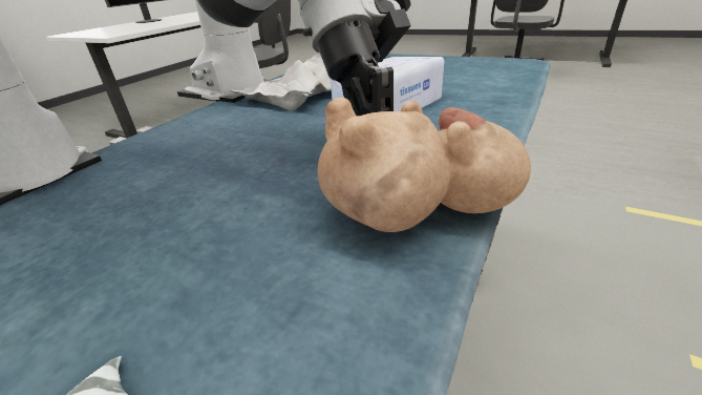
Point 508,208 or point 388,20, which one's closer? Point 388,20.
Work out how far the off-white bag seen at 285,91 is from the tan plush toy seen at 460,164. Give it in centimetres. Roughly 51.6 cm.
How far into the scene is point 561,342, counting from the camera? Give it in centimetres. Roughly 109.6 cm.
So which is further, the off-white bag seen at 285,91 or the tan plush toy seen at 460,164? The off-white bag.
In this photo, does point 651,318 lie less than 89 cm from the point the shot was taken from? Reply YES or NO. NO.
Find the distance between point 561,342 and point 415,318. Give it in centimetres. Roughly 103.9 cm.
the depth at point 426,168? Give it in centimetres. Roughly 33.8 cm.
